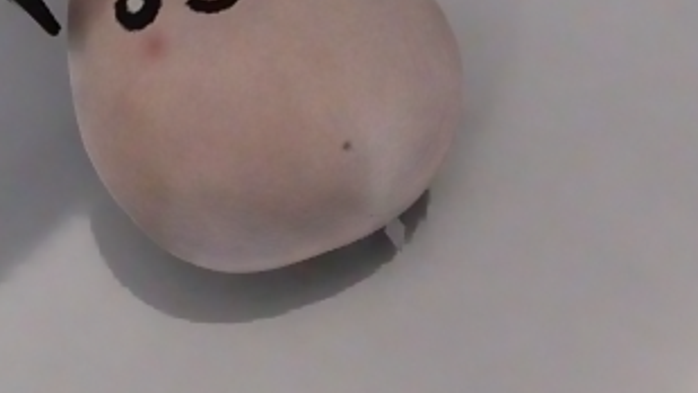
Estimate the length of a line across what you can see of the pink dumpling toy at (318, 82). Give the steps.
Actual size: about 8.7 cm
Opposite edges: (70, 82), (462, 82)
Size in pixels = 462 - 70 = 392 px
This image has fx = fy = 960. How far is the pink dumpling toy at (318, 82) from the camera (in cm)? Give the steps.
Depth = focal length * actual size / size in pixels = 960 * 8.7 / 392 = 21.3 cm
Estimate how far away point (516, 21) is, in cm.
25.8
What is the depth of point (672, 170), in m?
0.232
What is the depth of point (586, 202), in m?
0.235
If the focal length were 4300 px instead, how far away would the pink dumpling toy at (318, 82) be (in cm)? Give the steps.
Depth = focal length * actual size / size in pixels = 4300 * 8.7 / 392 = 95.4 cm
